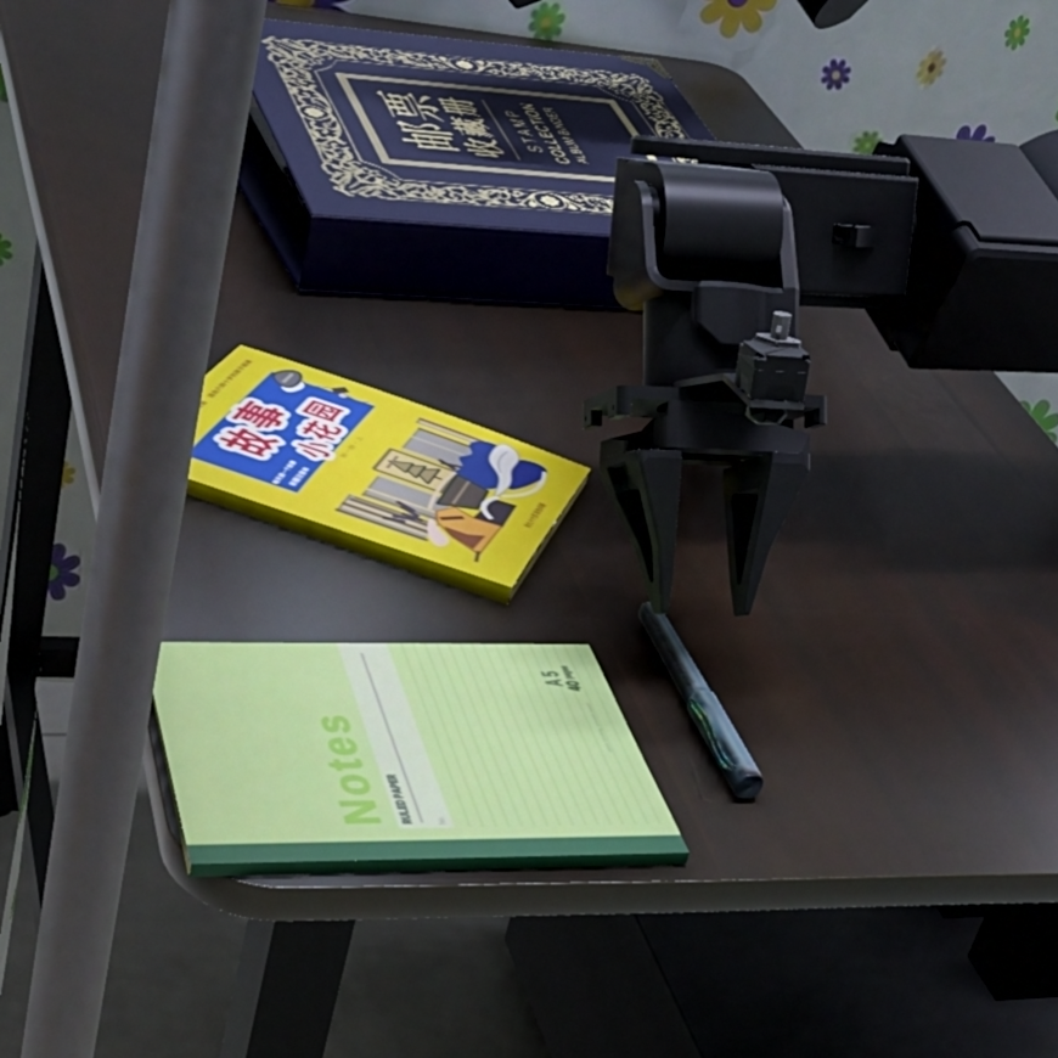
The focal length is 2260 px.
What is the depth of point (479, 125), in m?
1.452
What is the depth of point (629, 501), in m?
1.067
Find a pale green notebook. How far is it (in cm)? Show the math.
Position in the image: (305, 748)
Opposite edges: (165, 760), (637, 747)
Size in the image = sqrt((637 - 165)^2 + (760 - 747)^2) = 472 px
Actual size ≈ 21.2 cm
Distance = focal length * actual size / size in the image = 2260 * 21.2 / 472 = 101.5 cm
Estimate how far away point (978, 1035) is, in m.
1.696
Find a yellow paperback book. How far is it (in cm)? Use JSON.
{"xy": [287, 438], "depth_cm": 116.0}
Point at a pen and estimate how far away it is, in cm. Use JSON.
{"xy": [687, 685], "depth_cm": 106.3}
